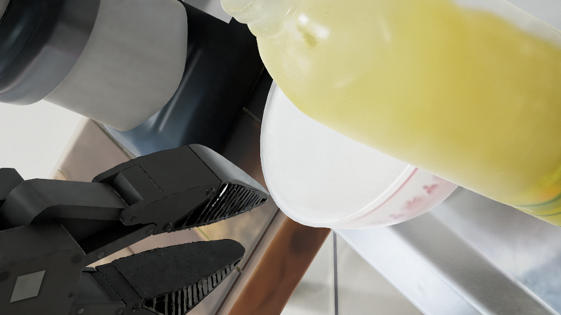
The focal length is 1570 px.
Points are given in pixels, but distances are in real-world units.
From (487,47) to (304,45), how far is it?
0.07 meters

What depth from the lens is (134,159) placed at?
68.7 centimetres

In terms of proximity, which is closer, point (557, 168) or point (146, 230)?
point (557, 168)

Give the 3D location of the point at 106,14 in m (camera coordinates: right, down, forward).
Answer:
(-0.172, -0.141, 1.550)

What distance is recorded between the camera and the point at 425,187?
73.2cm

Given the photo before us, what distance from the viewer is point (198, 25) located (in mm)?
1617

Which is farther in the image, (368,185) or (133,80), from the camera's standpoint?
(133,80)

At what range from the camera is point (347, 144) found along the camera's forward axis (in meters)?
0.83

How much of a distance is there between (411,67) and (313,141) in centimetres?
28.2

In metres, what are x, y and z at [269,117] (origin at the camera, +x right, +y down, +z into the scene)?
(-0.006, -0.021, 0.816)

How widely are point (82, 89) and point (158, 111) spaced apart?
9.0 centimetres

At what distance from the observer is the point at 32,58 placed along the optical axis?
150.1cm

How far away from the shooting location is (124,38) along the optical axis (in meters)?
1.56

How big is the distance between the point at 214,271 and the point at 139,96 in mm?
871

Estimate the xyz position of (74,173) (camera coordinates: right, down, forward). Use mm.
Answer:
(-245, 19, 1868)

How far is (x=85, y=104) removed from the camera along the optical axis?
5.233 ft

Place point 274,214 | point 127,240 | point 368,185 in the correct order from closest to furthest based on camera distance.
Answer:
point 127,240
point 368,185
point 274,214

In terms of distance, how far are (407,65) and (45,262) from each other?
0.579 feet

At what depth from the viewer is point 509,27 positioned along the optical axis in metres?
0.57

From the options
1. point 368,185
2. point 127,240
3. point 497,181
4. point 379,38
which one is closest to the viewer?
point 379,38

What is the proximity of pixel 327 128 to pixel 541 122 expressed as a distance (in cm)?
25.7

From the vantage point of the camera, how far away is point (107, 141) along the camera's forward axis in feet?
6.02
